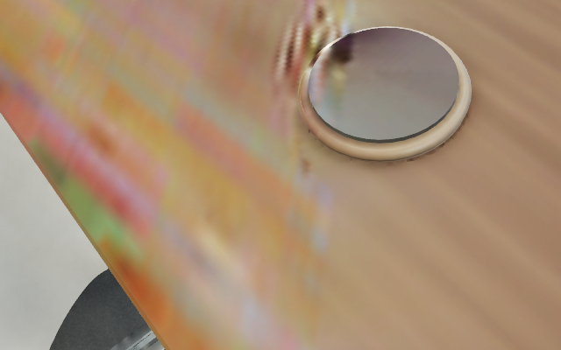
Please tell me whether the spot at (527, 240) or the spot at (188, 94) is farther from the camera. -> The spot at (188, 94)
What is the distance between the spot at (184, 102) and the round disc at (376, 120), measured point to point? Measure in inches. Round it. -> 2 inches
Depth estimate for the spot at (42, 91), please. Measure in inches. Round it. -> 9 inches
